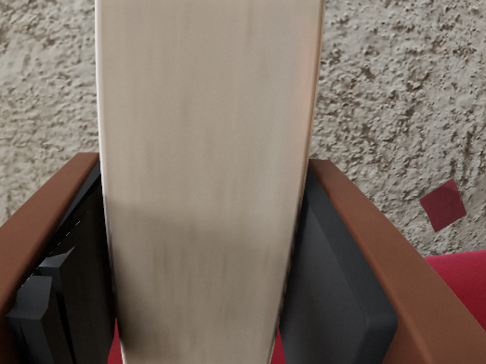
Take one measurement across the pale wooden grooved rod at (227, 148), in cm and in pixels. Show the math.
Real size ≈ 2.5 cm
Edges: (99, 145), (310, 150)
Apparent size = √((310 - 99)² + (150 - 145)²) = 211 px
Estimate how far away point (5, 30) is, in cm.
42.1
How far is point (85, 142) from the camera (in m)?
0.50
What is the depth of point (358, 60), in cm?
44.7
